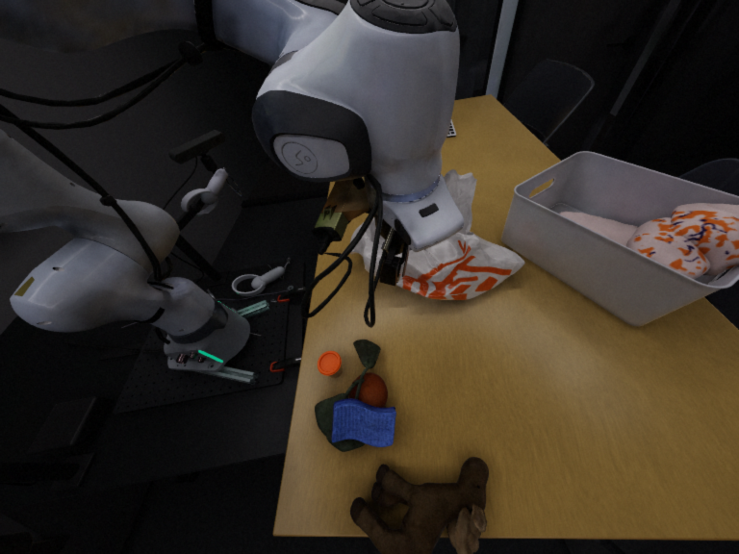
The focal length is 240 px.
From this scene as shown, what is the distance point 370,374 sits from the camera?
0.48m

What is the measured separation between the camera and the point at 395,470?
42.6cm

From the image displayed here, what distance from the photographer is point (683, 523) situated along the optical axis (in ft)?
1.13

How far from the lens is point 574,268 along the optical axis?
559 mm

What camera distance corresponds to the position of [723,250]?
42.9 centimetres

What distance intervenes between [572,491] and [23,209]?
868 mm

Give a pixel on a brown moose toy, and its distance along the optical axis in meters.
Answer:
(465,527), 0.324 meters

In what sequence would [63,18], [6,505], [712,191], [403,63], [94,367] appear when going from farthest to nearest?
[94,367] → [712,191] → [6,505] → [63,18] → [403,63]

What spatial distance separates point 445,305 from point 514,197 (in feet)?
1.05

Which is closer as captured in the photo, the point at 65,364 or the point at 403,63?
the point at 403,63

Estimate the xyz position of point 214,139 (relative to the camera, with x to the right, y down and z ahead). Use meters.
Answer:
(-0.493, -0.435, 0.762)

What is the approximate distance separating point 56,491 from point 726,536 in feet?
4.08

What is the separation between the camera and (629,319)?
51.2 cm

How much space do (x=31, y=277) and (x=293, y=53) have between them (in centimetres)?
46.9

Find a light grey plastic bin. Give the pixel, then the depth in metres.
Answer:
(593, 256), 0.510 metres

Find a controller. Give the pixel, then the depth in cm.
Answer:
(279, 270), 84.2 cm

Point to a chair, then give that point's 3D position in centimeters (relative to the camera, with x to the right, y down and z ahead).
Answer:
(569, 88), at (88.2, -83.5, 106.2)

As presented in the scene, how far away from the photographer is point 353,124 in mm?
188

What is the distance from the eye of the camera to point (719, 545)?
918mm

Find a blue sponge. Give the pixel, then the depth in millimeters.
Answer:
(380, 434), 422 millimeters

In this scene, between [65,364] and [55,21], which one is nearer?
[55,21]

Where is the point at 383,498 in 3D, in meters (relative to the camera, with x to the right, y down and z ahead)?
(0.022, 0.356, 0.385)
